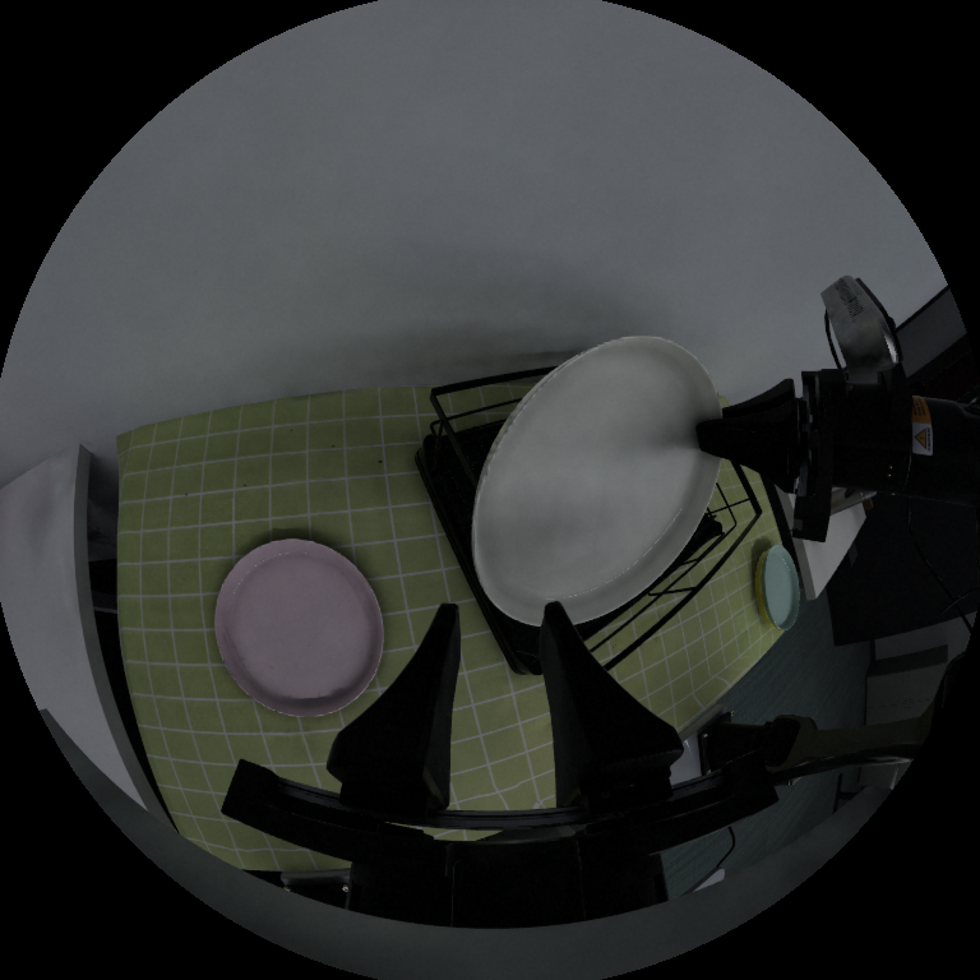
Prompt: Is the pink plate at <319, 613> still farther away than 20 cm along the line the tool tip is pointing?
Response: No

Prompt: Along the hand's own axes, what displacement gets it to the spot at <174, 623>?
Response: Left: 35.4 cm, down: 14.4 cm, forward: 6.7 cm

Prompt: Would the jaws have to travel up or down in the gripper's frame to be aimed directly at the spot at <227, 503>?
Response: Down

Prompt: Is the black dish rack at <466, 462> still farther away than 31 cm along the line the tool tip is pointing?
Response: No

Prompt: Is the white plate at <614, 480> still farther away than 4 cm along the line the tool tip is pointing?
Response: Yes

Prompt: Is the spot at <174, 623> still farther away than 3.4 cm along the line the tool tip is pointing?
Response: Yes

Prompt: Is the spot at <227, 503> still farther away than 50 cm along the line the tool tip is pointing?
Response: No

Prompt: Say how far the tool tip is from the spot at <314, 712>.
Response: 28.0 cm

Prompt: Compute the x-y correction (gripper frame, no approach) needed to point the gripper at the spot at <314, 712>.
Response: Left: 17.7 cm, down: 21.3 cm

